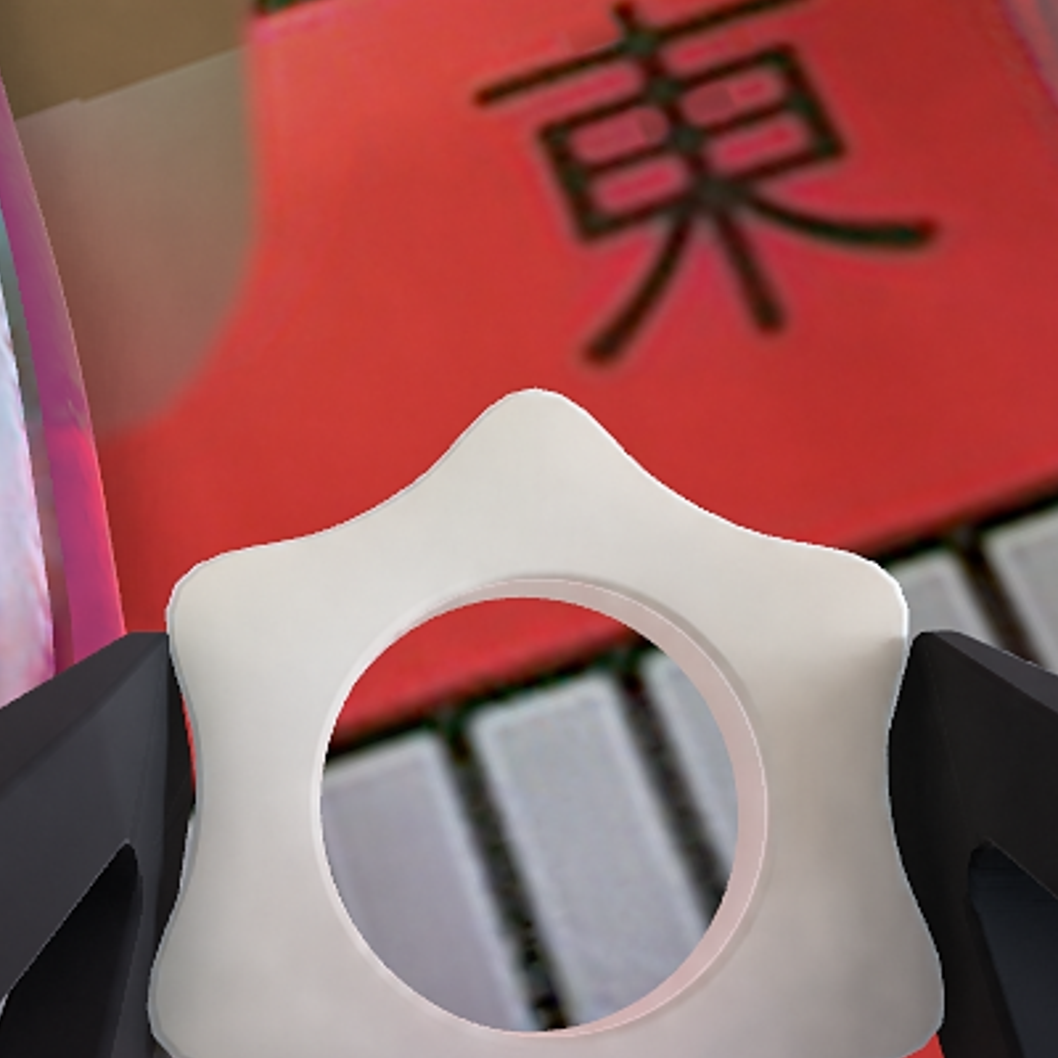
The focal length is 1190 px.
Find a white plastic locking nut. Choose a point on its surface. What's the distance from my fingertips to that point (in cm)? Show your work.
Where the fingertips would meet: at (539, 703), depth ≈ 8.5 cm
White plastic locking nut: at (810, 884), depth ≈ 7.7 cm
Ahead = object depth - fingertip depth = 7.7 - 8.5 = -0.8 cm
Right of the fingertips ≈ 1.7 cm
Down from the fingertips ≈ 1.1 cm
Distance = √(ahead² + right² + down²) = √((-0.8)² + 1.7² + 1.1²) = 2.2 cm
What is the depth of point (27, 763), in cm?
5.6
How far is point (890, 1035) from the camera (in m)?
0.075
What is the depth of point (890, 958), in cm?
7.6
